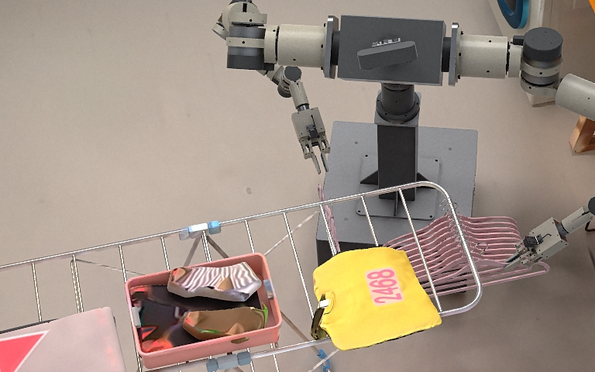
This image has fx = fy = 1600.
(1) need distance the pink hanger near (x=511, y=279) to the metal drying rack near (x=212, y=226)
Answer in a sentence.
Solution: The 3D distance between the pink hanger near (x=511, y=279) and the metal drying rack near (x=212, y=226) comes to 0.86 m.
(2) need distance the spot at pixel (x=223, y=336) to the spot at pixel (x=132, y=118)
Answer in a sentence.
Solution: The 3D distance between the spot at pixel (x=223, y=336) and the spot at pixel (x=132, y=118) comes to 1.88 m.
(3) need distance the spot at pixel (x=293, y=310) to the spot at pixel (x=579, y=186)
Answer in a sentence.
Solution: The 3D distance between the spot at pixel (x=293, y=310) and the spot at pixel (x=579, y=186) comes to 1.12 m.
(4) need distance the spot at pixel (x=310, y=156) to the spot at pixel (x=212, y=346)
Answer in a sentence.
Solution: The 3D distance between the spot at pixel (x=310, y=156) and the spot at pixel (x=212, y=346) comes to 0.77 m.
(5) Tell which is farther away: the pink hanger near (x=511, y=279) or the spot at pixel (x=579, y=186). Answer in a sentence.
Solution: Ranking the pink hanger near (x=511, y=279) and the spot at pixel (x=579, y=186) by depth, the farther comes out as the spot at pixel (x=579, y=186).
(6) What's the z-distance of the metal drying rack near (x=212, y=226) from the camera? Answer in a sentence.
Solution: Seen from the camera, the metal drying rack near (x=212, y=226) lies at a depth of 4.50 m.
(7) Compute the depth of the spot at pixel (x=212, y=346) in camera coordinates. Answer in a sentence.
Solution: The camera depth at the spot at pixel (x=212, y=346) is 4.20 m.
